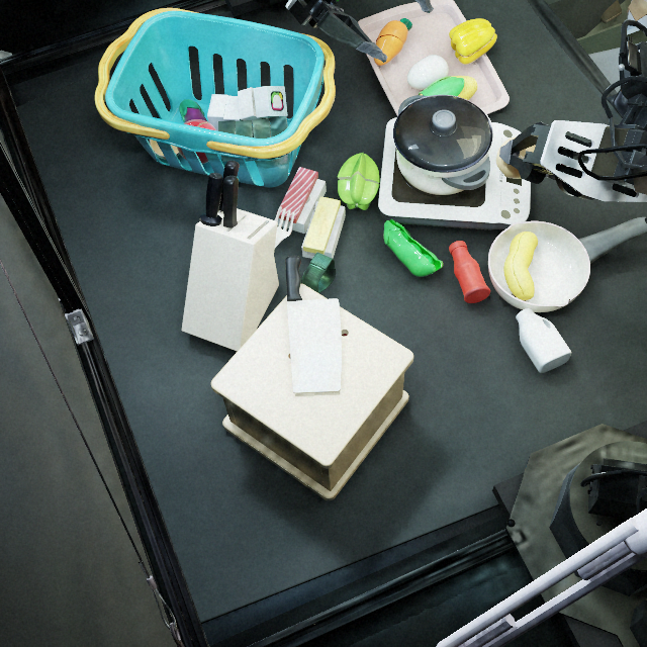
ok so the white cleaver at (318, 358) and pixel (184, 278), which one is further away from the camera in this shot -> pixel (184, 278)
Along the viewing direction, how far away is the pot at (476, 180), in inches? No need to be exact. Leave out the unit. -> 43
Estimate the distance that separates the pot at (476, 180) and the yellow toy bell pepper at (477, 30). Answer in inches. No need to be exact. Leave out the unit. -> 10
